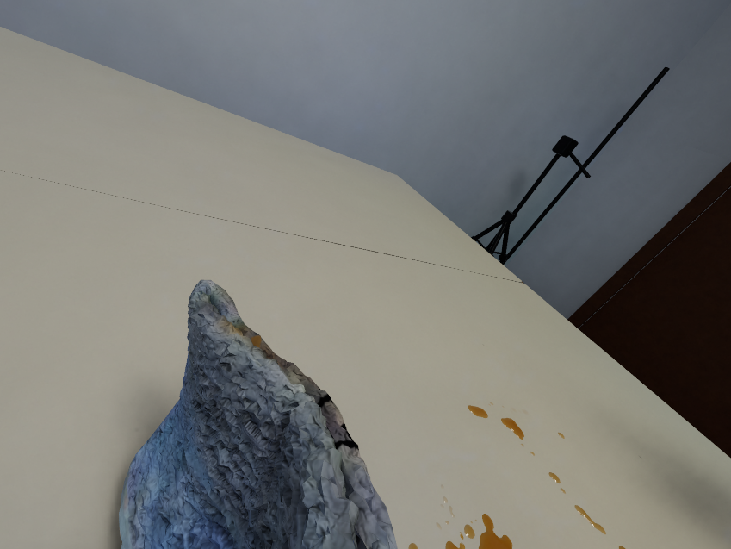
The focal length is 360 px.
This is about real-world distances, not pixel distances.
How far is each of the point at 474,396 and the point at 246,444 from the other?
1.160ft

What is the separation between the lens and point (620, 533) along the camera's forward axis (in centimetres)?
37.9

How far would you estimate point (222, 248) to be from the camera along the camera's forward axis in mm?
394

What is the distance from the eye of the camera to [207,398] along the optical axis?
0.128m

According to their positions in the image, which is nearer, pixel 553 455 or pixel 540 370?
pixel 553 455

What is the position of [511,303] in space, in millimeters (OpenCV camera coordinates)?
(269, 52, 763)

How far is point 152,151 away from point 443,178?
1.655 metres

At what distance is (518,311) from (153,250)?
0.650 meters

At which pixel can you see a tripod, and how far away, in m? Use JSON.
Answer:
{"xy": [491, 249], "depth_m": 1.981}

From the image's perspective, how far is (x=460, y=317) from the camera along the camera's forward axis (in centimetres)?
58.3

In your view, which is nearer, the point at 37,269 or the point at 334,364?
the point at 37,269

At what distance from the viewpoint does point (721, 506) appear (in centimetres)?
52.8

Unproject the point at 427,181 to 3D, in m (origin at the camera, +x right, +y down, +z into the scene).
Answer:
(0.288, -0.493, 1.913)

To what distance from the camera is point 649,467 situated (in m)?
0.511

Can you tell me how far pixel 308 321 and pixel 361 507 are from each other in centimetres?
29.7

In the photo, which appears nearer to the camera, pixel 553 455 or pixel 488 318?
pixel 553 455

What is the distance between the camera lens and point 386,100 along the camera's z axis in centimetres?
150.4

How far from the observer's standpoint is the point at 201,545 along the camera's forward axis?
0.411 feet
